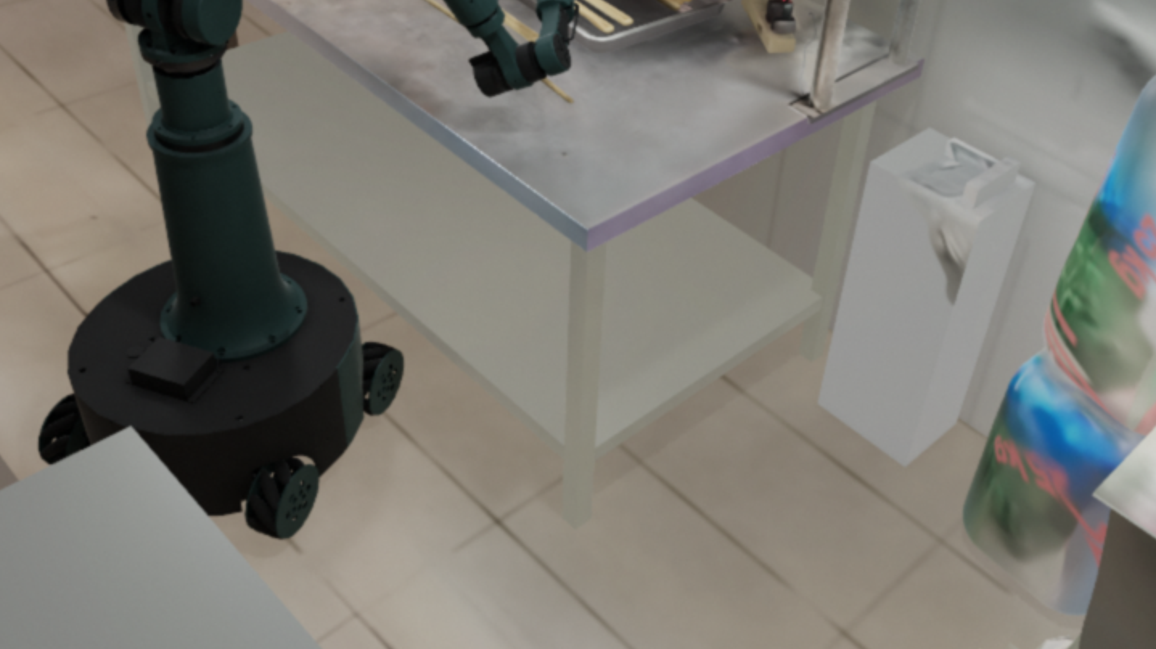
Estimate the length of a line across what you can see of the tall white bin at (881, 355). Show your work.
True size ~ 30.5 cm
Edges: (845, 273), (990, 321)
Size in pixels = sqrt((990 - 845)**2 + (321 - 273)**2) = 153 px
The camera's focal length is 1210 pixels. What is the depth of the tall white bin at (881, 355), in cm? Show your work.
Depth = focal length * true size / size in pixels = 1210 * 30.5 / 153 = 241.2 cm
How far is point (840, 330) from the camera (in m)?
2.459
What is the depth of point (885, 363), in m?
2.408
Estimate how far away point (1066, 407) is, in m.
2.041
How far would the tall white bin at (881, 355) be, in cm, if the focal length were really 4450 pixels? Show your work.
Depth = focal length * true size / size in pixels = 4450 * 30.5 / 153 = 887.1 cm
